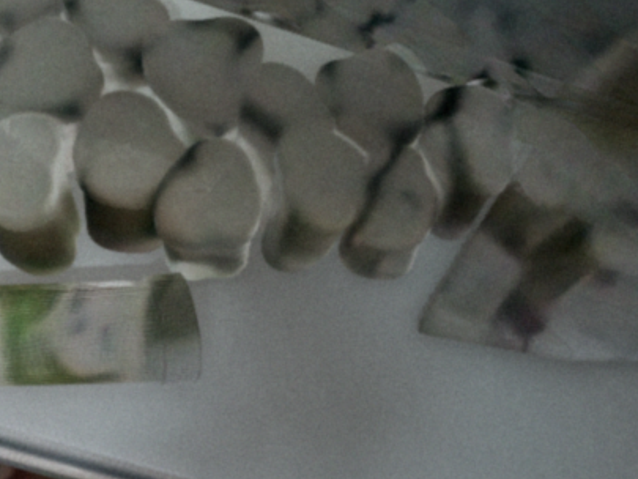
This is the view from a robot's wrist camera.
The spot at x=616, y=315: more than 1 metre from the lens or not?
no
